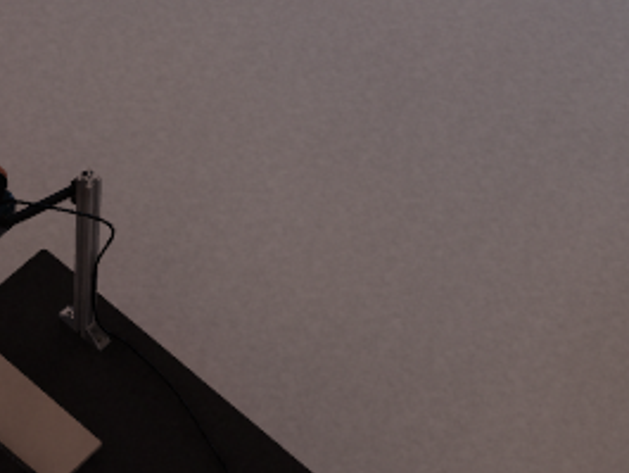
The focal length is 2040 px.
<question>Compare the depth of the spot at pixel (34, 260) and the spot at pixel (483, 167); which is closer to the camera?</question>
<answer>the spot at pixel (34, 260)</answer>
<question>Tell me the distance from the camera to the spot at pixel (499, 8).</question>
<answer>~378 cm</answer>
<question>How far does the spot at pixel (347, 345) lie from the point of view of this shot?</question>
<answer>~336 cm</answer>
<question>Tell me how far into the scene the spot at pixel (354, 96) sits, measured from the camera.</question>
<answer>~363 cm</answer>
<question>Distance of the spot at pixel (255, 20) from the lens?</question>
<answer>~370 cm</answer>
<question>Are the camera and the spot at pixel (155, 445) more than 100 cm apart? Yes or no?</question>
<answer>yes</answer>
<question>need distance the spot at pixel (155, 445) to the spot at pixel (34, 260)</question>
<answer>~30 cm</answer>
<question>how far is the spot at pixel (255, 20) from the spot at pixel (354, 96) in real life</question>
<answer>~24 cm</answer>
